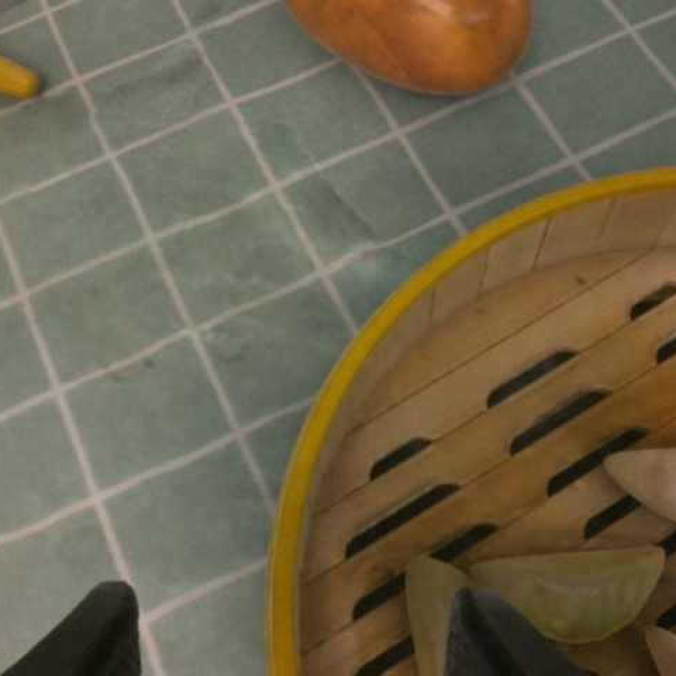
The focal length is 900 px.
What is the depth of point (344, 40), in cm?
29.9
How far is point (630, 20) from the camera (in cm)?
32.9
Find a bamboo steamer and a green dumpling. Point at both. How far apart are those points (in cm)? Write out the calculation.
Bamboo steamer: pixel (561, 269), depth ≈ 26.2 cm
Green dumpling: pixel (565, 593), depth ≈ 20.5 cm
Offset across the image ≈ 8.0 cm
Depth offset = 26.2 - 20.5 = 5.7 cm
Total distance = √(offset across the image² + depth offset²) = √(8.0² + 5.7²) = 9.8 cm
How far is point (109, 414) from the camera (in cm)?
28.6
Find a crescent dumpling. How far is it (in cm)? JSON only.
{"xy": [664, 487], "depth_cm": 21.8}
